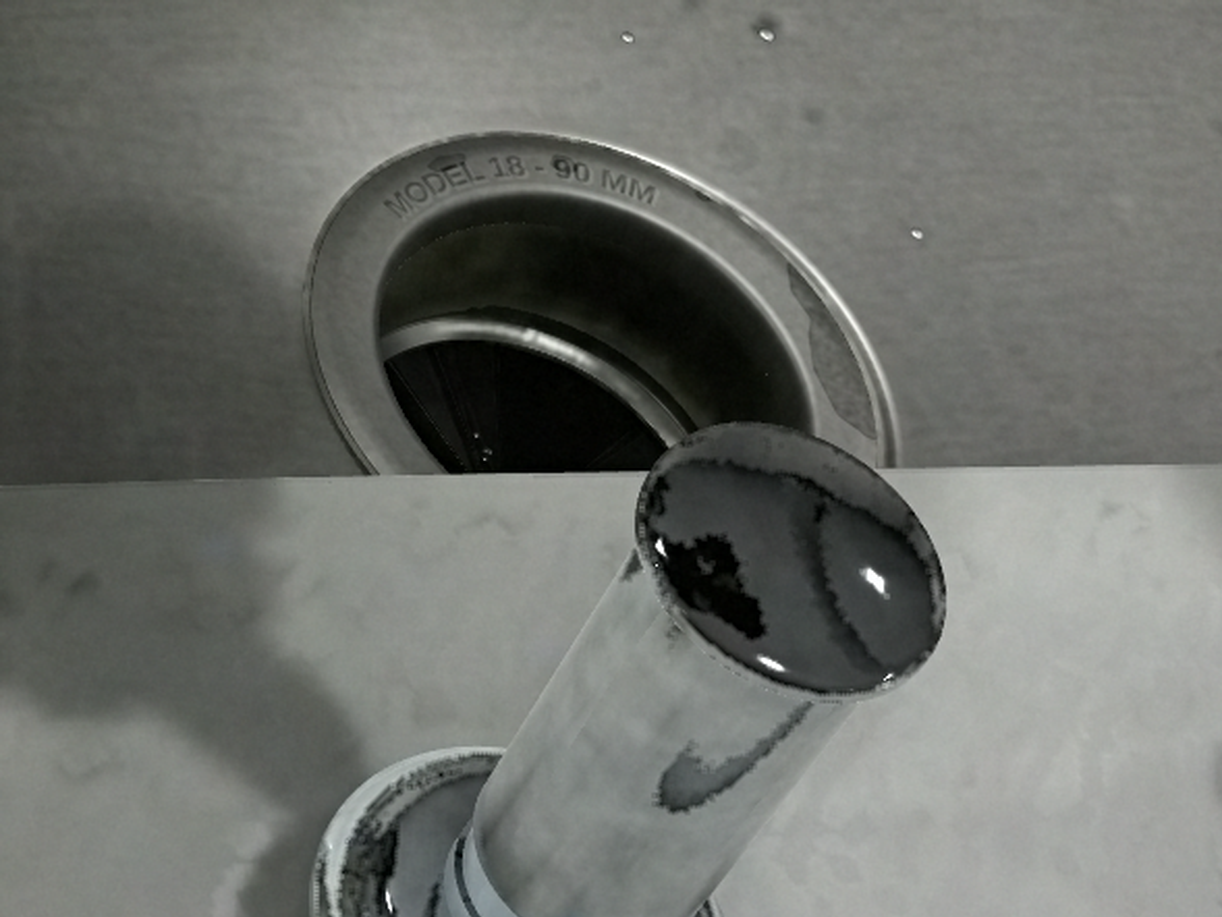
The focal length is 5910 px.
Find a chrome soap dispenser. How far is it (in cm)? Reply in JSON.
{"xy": [776, 658], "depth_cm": 64.8}
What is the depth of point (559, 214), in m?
1.16
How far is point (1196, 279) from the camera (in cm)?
121.0
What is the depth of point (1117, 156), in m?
1.22
